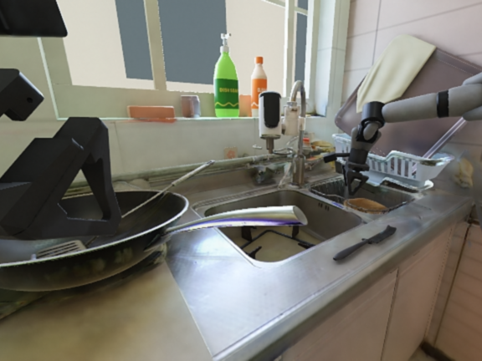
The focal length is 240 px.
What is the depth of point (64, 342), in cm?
28.2
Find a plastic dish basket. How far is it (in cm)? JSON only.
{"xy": [374, 175], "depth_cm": 95.1}
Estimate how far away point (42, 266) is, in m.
0.273
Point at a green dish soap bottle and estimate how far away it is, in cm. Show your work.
Pixel: (224, 107)
Edge pixels: (224, 51), (227, 117)
Apparent size = √((227 - 224)² + (117 - 51)²) = 66 px
Actual size ≈ 21.6 cm
Depth = focal length × actual size / apparent size = 240 × 21.6 / 66 = 78.5 cm
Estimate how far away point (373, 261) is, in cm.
45.6
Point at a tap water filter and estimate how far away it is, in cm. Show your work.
Pixel: (268, 123)
Edge pixels: (259, 122), (305, 121)
Apparent size = √((305 - 259)² + (122 - 121)²) = 46 px
Actual size ≈ 12.9 cm
Depth = focal length × actual size / apparent size = 240 × 12.9 / 46 = 67.3 cm
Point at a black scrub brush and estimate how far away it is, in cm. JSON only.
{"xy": [343, 255], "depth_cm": 45.6}
